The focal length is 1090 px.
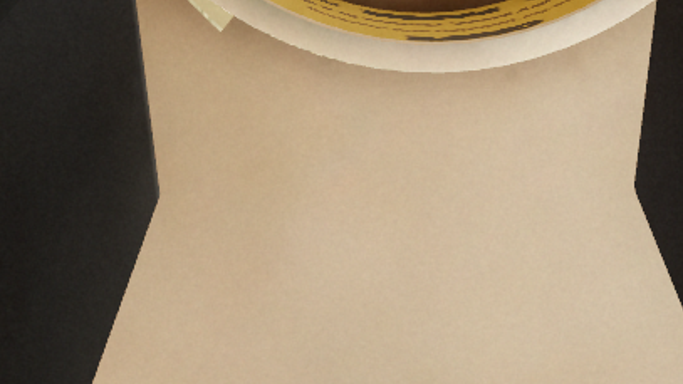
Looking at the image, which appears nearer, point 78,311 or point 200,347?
point 78,311

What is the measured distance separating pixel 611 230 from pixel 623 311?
0.043ft

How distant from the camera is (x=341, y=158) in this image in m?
0.16

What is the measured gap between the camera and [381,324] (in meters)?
0.16

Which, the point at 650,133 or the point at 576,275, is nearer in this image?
the point at 650,133

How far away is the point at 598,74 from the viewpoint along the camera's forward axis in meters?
0.15

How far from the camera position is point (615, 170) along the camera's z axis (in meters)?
0.16

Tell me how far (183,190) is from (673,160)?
8.8 cm

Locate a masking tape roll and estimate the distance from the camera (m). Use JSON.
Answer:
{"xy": [438, 39], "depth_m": 0.129}

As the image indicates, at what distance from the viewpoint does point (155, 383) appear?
0.549ft

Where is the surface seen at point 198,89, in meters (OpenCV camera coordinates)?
(-0.020, -0.014, 0.154)

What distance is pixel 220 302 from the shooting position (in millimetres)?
163

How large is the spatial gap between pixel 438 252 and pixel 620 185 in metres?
0.03

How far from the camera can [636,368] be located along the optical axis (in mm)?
165

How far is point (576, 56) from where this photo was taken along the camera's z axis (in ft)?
0.49

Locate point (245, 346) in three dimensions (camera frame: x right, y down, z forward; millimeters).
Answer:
(-14, 23, 165)

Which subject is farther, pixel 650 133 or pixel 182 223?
pixel 182 223

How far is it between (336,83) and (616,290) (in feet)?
0.17
